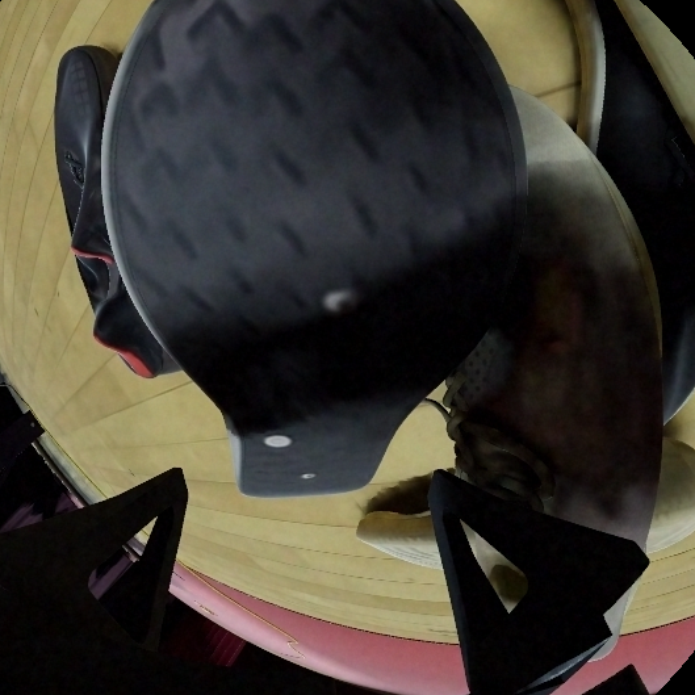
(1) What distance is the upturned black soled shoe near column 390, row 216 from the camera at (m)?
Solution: 0.06 m.
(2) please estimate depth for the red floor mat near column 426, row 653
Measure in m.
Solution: 0.49 m.
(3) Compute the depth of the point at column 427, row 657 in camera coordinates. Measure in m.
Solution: 0.51 m.
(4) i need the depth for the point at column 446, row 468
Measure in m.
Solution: 0.20 m.
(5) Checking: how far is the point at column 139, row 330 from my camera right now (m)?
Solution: 0.18 m.
